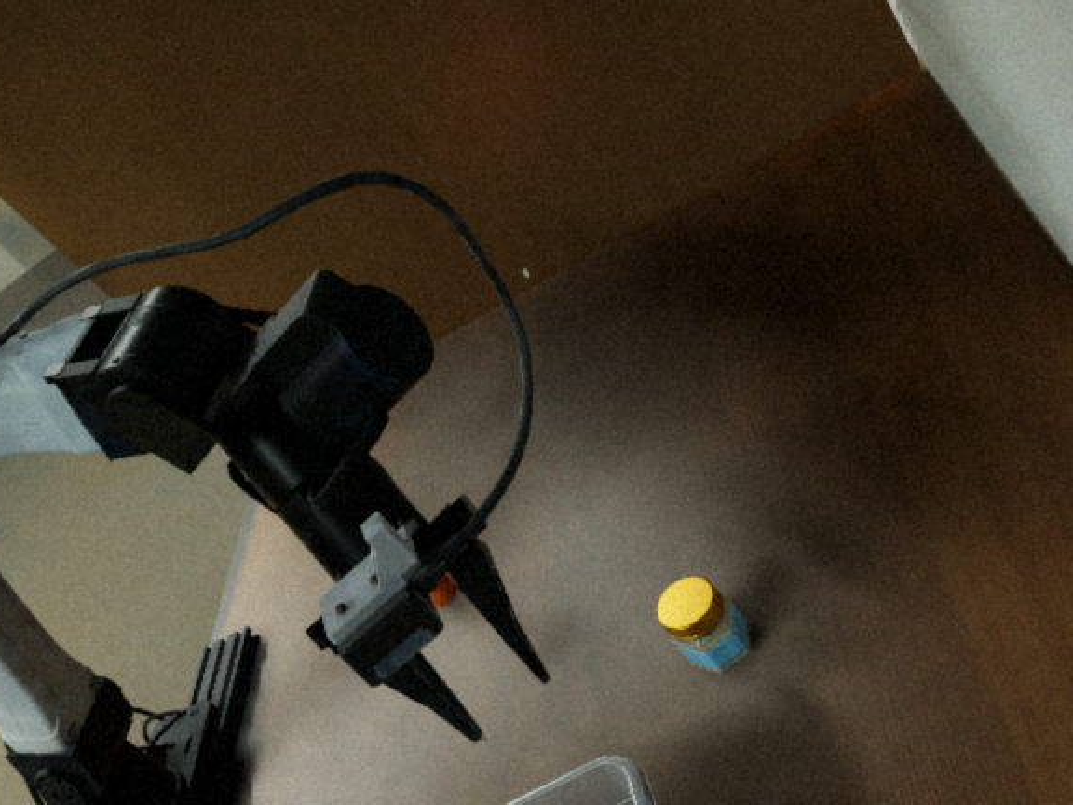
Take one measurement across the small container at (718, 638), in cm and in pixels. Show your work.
True size ≈ 4.3 cm
Endpoints: (690, 661), (743, 618)
Apparent size = √((743 - 690)² + (661 - 618)²) = 68 px
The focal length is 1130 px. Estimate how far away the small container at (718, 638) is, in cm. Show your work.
Depth = focal length · true size / apparent size = 1130 · 4.3 / 68 = 71.5 cm
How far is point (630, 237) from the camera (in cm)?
115.0
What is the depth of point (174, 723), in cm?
98.8
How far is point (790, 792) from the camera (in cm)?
62.5
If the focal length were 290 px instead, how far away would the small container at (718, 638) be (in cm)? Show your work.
Depth = focal length · true size / apparent size = 290 · 4.3 / 68 = 18.3 cm
